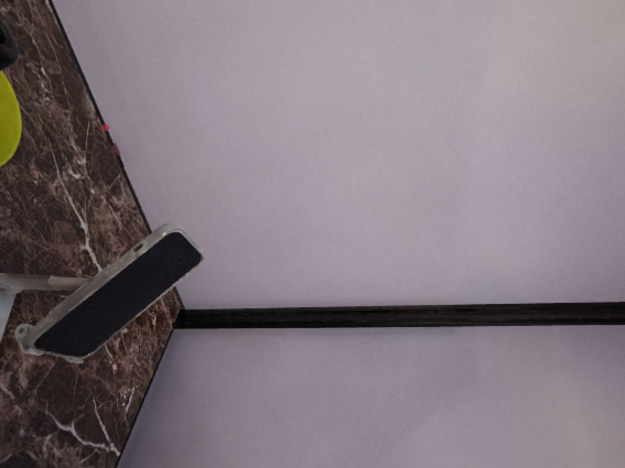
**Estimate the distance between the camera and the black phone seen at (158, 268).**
Approximately 0.334 meters

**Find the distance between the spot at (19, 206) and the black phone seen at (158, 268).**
Approximately 0.206 meters

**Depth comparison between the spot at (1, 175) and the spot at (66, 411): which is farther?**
The spot at (66, 411)

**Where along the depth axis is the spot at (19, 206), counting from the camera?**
Approximately 0.399 meters

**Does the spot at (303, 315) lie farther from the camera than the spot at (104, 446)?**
Yes

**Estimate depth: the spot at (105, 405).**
Approximately 0.527 meters

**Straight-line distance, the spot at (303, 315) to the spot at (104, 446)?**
Approximately 0.416 meters

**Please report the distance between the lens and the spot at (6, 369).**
Approximately 0.373 meters

